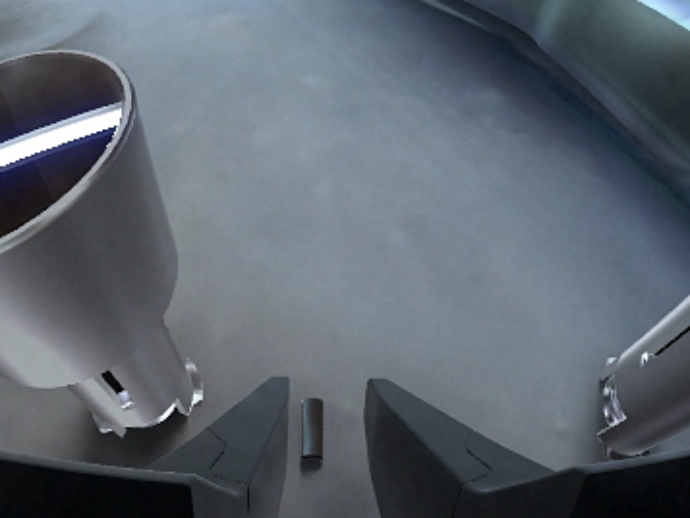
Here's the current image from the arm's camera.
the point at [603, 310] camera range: 14.9 cm.
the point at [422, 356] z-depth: 13.3 cm.
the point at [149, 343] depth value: 8.1 cm.
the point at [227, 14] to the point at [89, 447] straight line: 22.5 cm.
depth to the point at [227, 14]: 23.9 cm.
